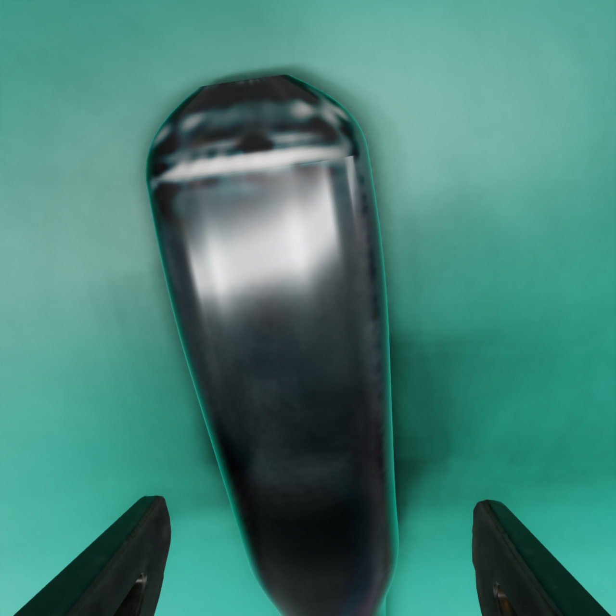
Operator: Is the spot at x=450, y=301 within a radius of 94 mm around the gripper fingertips?
Robot: Yes
Operator: What is the spot at x=92, y=197's position relative to the fingertips, in the tool frame?
Robot: 44 mm to the left, 68 mm up, 16 mm forward
Operator: Which direction and how far sideways to align the fingertips with the spot at x=468, y=348?
Robot: 33 mm to the right
